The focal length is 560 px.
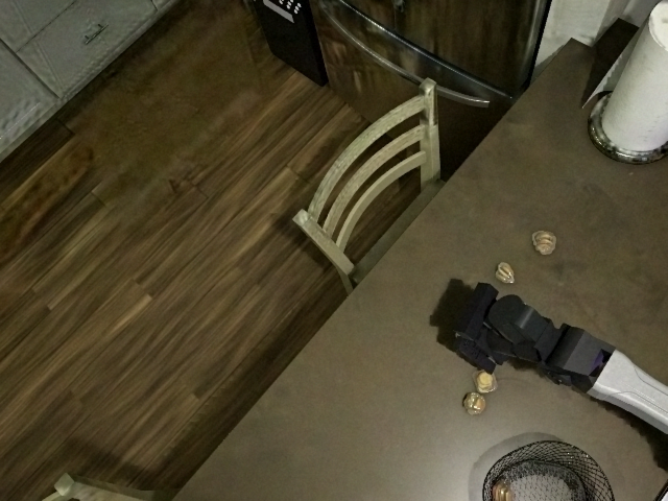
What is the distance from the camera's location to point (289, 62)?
252.7 centimetres

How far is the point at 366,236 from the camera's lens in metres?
2.201

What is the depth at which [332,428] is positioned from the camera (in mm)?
1073

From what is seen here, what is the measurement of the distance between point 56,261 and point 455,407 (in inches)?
76.38

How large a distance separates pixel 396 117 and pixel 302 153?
3.676ft

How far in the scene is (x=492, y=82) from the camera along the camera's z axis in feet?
5.089

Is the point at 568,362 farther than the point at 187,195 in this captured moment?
No

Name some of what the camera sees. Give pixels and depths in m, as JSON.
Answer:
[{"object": "clear packet", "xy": [479, 377], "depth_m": 1.036}, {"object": "black basket", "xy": [577, 485], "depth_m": 0.970}, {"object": "light wooden chair", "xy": [329, 247], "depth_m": 1.327}, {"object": "silver paper towel holder", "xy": [601, 144], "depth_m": 1.180}]

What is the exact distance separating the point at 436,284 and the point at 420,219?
0.148 m

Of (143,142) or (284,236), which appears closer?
(284,236)

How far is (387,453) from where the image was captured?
41.00 inches

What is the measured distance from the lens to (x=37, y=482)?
2.048m

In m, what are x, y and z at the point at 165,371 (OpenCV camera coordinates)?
(-0.636, 0.455, 2.128)

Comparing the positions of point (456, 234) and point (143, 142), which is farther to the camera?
point (143, 142)

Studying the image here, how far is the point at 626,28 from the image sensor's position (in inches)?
51.00

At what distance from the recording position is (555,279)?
1111 mm

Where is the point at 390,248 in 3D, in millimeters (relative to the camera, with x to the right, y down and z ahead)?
(120, -3, 1188)

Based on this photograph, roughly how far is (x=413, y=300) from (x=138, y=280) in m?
1.491
